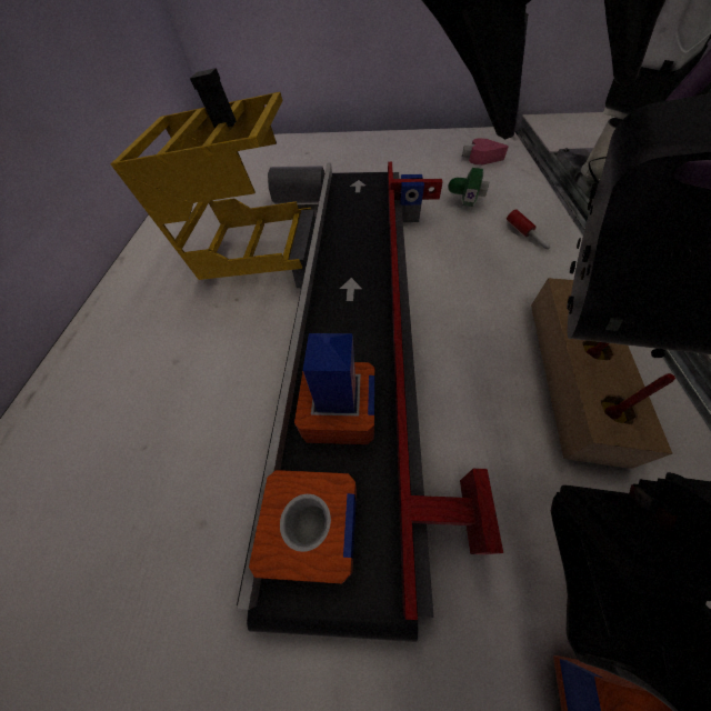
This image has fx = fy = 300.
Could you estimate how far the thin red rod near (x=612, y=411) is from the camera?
10.0 inches
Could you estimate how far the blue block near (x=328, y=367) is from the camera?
7.5 inches
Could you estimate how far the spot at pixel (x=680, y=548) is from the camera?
4.4 inches
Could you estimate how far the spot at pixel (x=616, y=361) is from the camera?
10.9 inches
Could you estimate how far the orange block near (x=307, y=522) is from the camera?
8.7 inches
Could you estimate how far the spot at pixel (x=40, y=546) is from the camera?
9.8 inches
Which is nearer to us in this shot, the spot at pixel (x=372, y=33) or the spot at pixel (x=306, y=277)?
the spot at pixel (x=306, y=277)
